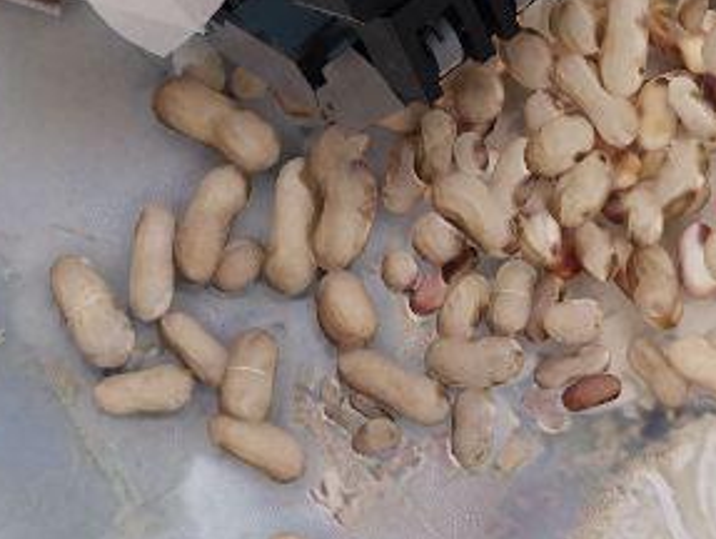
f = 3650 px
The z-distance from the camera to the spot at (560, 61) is 113.8 cm.
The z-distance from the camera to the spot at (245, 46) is 112.3 cm.
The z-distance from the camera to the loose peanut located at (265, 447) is 112.4 cm.
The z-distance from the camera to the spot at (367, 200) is 113.9 cm.
